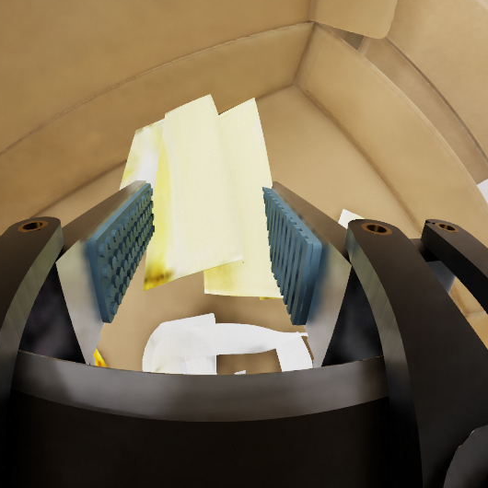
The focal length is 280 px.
Measured left/right from the fingertips, the spot at pixel column 260, row 1 sits 0.039 m right.
The remaining forward travel before the fingers are even with the spot at pixel column 260, row 1 is 0.096 m.
For the TCP to aim directly at the spot at pixel column 15, row 47, the required in-plane correction is 0.103 m left and 0.086 m up.
The approach-axis offset between the TCP and the spot at pixel column 321, row 52 is 0.145 m.
In the gripper's forward direction, the gap from the tips to the spot at pixel column 15, row 47 measures 0.021 m.
The in-plane displacement between the gripper axis and the spot at pixel column 321, row 52 amounts to 0.107 m right and 0.110 m up.
